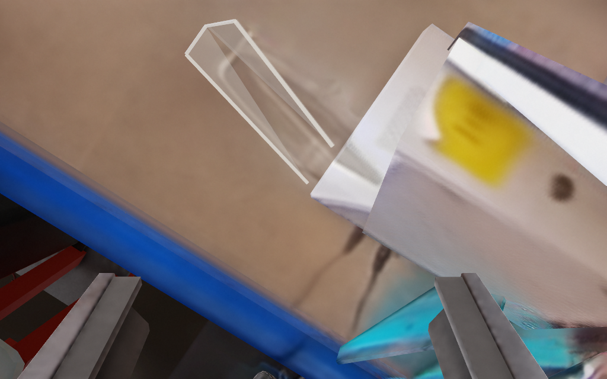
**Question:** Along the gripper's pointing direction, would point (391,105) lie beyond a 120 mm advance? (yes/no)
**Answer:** Yes.

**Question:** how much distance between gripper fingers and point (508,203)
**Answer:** 120 mm.

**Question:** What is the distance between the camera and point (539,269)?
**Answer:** 256 mm.

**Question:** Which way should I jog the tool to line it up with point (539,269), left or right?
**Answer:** Right.

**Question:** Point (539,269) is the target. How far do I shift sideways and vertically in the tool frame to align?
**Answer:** 127 mm right, then 56 mm down.

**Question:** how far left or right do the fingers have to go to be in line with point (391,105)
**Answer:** 67 mm right.

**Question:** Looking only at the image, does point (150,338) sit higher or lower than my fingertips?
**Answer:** Lower.

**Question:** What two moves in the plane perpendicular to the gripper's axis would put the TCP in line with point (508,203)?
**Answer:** 97 mm right, then 10 mm down.

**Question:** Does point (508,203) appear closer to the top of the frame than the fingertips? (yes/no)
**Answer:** Yes.

